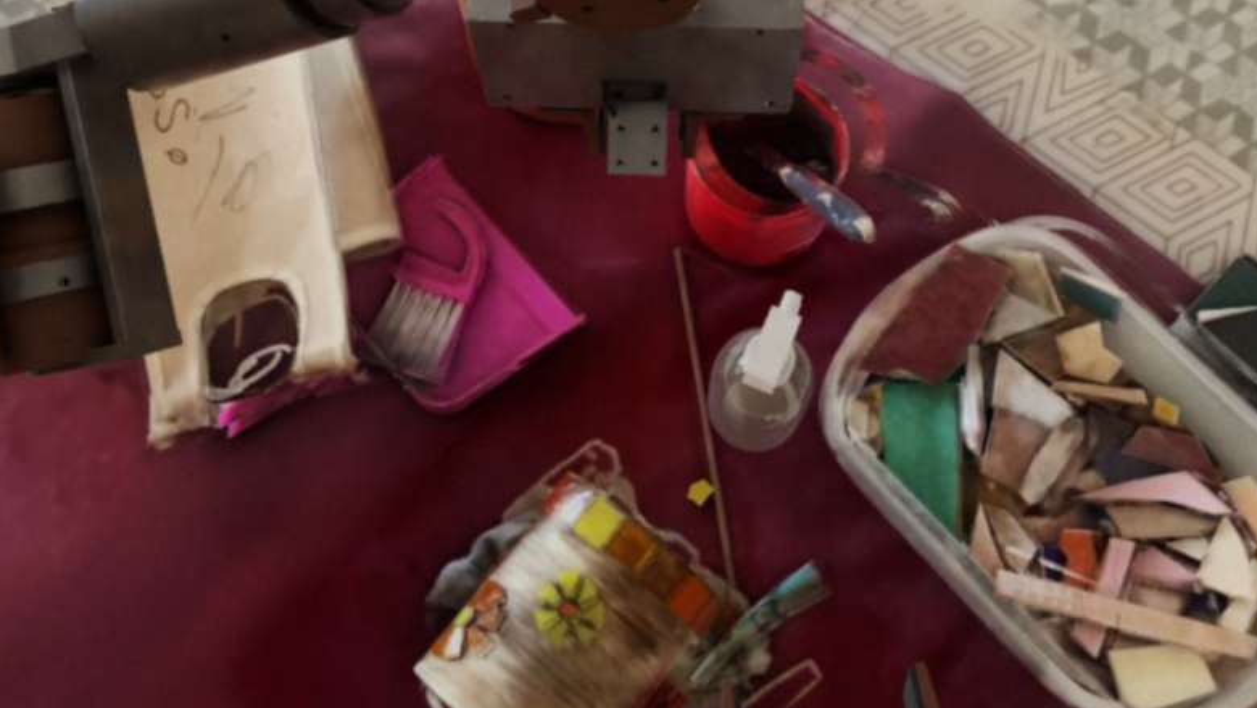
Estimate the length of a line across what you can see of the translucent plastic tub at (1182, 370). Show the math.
Physical size ≈ 19.8 cm
Opposite edges: (969, 607), (1200, 359)
Size in the image = √((1200 - 969)² + (607 - 359)²) = 339 px
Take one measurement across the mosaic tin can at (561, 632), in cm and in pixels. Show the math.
Physical size ≈ 10.3 cm
Opposite edges: (491, 575), (646, 701)
Size in the image = √((646 - 491)² + (701 - 575)²) = 200 px
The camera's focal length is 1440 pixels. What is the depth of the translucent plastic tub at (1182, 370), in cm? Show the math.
Depth = focal length × physical size / size in the image = 1440 × 19.8 / 339 = 84.1 cm
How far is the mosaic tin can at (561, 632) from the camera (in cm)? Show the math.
Depth = focal length × physical size / size in the image = 1440 × 10.3 / 200 = 74.2 cm
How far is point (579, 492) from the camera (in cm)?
75.8
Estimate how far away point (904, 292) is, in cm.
84.3
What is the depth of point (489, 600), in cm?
73.6
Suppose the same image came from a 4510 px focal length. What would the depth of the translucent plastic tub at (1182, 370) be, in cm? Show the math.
Depth = focal length × physical size / size in the image = 4510 × 19.8 / 339 = 263.4 cm
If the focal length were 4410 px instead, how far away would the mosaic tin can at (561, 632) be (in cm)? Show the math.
Depth = focal length × physical size / size in the image = 4410 × 10.3 / 200 = 227.1 cm
